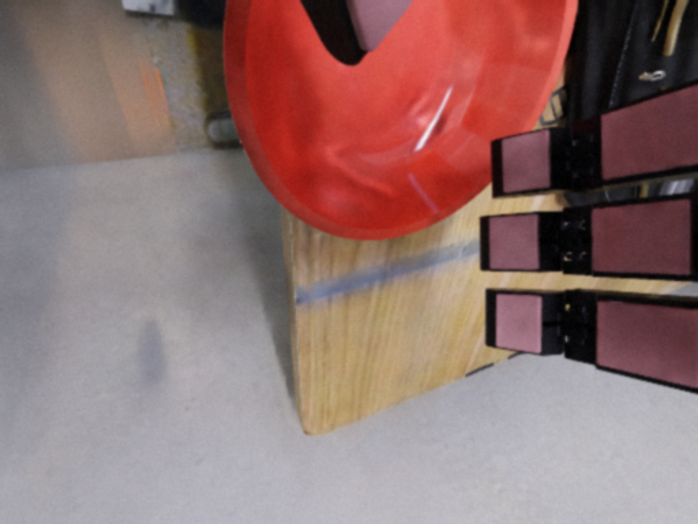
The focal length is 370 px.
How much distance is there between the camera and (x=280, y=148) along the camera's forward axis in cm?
17.1

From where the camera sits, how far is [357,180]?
213 millimetres

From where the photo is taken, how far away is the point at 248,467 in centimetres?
38.8

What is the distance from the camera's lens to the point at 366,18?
93mm

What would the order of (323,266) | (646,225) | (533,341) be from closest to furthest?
(646,225)
(533,341)
(323,266)

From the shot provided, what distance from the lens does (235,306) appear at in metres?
0.57

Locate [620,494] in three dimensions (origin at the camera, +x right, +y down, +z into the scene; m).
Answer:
(0.286, 0.245, 0.389)

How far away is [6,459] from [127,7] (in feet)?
2.69

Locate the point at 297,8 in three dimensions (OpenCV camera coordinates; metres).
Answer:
(-0.022, -0.109, 0.160)

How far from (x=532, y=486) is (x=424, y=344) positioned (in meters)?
0.19

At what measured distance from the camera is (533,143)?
15.4 cm

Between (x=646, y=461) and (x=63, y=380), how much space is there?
69.3 cm

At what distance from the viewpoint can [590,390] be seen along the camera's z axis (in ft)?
1.60

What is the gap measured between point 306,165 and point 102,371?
441 mm

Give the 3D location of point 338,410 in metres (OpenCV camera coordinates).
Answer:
(-0.011, 0.159, 0.397)

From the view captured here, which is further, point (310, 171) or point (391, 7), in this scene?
point (310, 171)

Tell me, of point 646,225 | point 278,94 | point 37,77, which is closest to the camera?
point 646,225

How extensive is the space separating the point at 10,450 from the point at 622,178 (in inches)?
22.27

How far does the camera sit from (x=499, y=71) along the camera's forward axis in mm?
202

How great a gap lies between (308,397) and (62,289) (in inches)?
18.42

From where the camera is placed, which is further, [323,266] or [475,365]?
[475,365]

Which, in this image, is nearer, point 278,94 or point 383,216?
point 278,94

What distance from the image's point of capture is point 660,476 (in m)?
0.41
